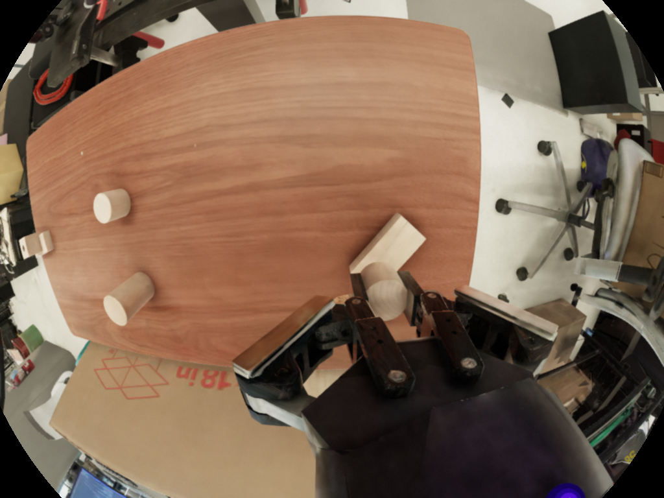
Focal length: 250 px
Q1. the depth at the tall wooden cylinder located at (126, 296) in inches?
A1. approximately 6.7 in

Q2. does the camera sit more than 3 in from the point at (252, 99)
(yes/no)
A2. yes

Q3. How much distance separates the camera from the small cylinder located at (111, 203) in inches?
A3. approximately 6.4 in

